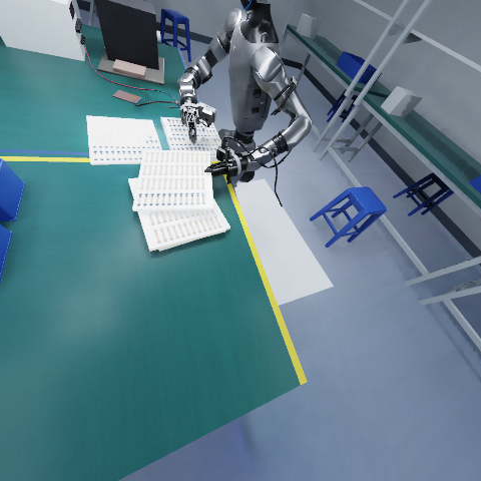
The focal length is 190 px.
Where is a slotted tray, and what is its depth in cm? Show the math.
Position in the image: (187, 180)
Edge pixels: (138, 180), (211, 180)
Apparent size = 211 − 138 = 73 px
Real size ≈ 20.9 cm
Distance from the camera = focal length × real size / apparent size = 190 × 20.9 / 73 = 54.4 cm
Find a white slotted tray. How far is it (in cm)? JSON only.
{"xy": [122, 135], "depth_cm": 65.8}
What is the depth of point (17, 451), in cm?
27.8
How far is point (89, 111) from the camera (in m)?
0.684
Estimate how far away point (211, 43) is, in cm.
69.6
